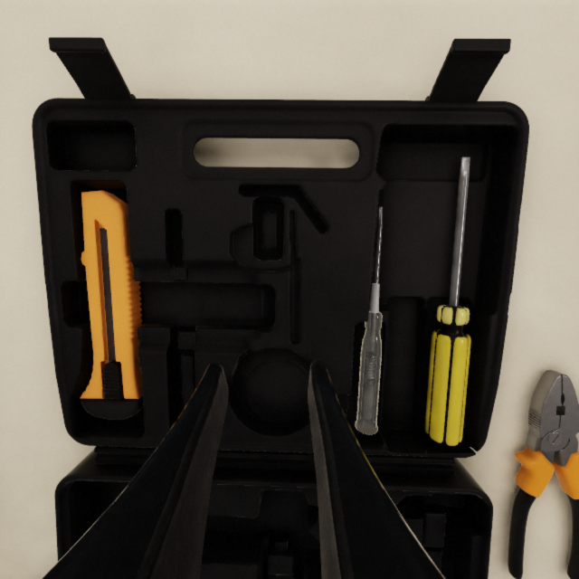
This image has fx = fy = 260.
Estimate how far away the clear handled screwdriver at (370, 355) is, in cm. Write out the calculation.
Actual size ≈ 13.2 cm
Edge pixels: (366, 434), (377, 219)
Apparent size = sqrt((377 - 366)^2 + (434 - 219)^2) = 215 px
Depth = focal length * actual size / apparent size = 260 * 13.2 / 215 = 16.0 cm
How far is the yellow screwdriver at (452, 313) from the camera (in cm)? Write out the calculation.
Actual size ≈ 17.6 cm
Edge pixels: (443, 442), (465, 157)
Apparent size = sqrt((465 - 443)^2 + (442 - 157)^2) = 286 px
Depth = focal length * actual size / apparent size = 260 * 17.6 / 286 = 16.0 cm
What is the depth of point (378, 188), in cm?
14.6
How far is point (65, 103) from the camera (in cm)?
14.3
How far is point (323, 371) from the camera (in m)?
0.101
